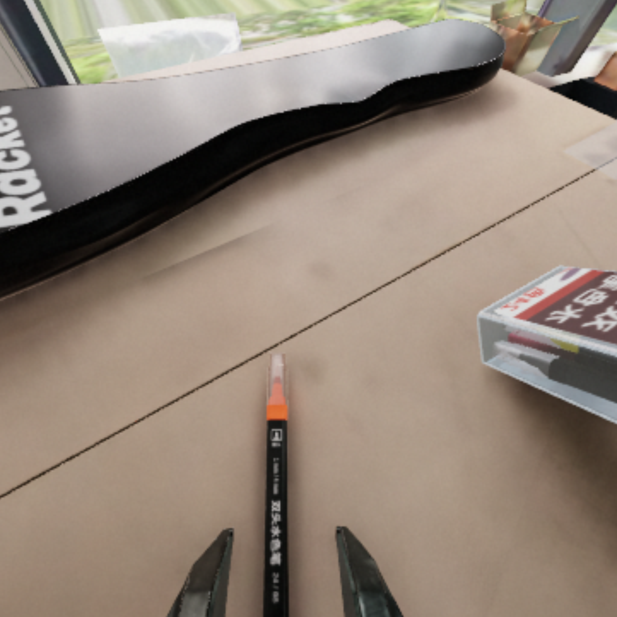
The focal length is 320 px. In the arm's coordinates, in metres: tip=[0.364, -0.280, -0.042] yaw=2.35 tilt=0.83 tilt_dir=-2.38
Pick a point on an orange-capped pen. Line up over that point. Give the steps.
Orange-capped pen: at (277, 501)
Going straight down, the gripper lands at: (284, 530)
Error right in the image: about -0.003 m
Error up in the image: about 0.010 m
Image right, in the arm's axes = (cos(yaw), sin(yaw)) = (cos(2.35), sin(2.35)) = (-0.703, 0.711)
Image up, in the arm's axes = (-sin(yaw), cos(yaw)) = (-0.711, -0.703)
Move = error right * image right + error up * image up = -0.003 * (-0.703, 0.711) + 0.010 * (-0.711, -0.703) = (-0.005, -0.009) m
Goal = tip + move = (0.364, -0.280) + (-0.005, -0.009) = (0.359, -0.289) m
Distance to move = sqrt((-0.005)^2 + (-0.009)^2) = 0.010 m
Already lined up (within 0.02 m)? 0.010 < 0.02, so yes
